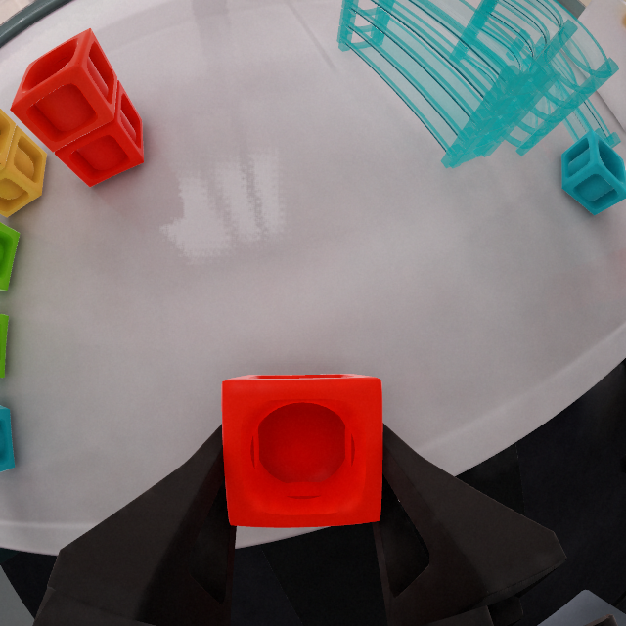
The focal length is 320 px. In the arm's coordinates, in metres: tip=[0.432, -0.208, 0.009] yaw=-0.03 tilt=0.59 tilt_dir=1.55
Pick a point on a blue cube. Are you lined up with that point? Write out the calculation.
Blue cube: pixel (590, 178)
Where the gripper would land: (299, 408)
Offset right in the image: about 0.221 m
Offset up in the image: about 0.148 m
Image right, in the arm's axes = (cos(yaw), sin(yaw)) = (cos(-0.03), sin(-0.03)) = (1.000, -0.030)
Image up, in the arm's axes = (-sin(yaw), cos(yaw)) = (0.030, 1.000)
Move = offset right * image right + offset up * image up = 0.221 * (1.000, -0.030) + 0.148 * (0.030, 1.000) = (0.225, 0.141) m
Goal = tip + move = (0.432, -0.208) + (0.225, 0.141) = (0.657, -0.067) m
Distance to move = sqrt(0.225^2 + 0.141^2) = 0.266 m
Lined up (within 0.02 m)? 0.266 >= 0.02, so no
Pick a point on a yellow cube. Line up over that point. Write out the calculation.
Yellow cube: pixel (30, 168)
Where the gripper would land: (299, 408)
Offset right in the image: about -0.202 m
Offset up in the image: about 0.155 m
Image right, in the arm's axes = (cos(yaw), sin(yaw)) = (cos(-0.03), sin(-0.03)) = (1.000, -0.030)
Image up, in the arm's axes = (-sin(yaw), cos(yaw)) = (0.030, 1.000)
Move = offset right * image right + offset up * image up = -0.202 * (1.000, -0.030) + 0.155 * (0.030, 1.000) = (-0.197, 0.161) m
Goal = tip + move = (0.432, -0.208) + (-0.197, 0.161) = (0.235, -0.047) m
Distance to move = sqrt((-0.197)^2 + 0.161^2) = 0.254 m
Lined up to begin with (within 0.02 m)? 0.254 >= 0.02, so no
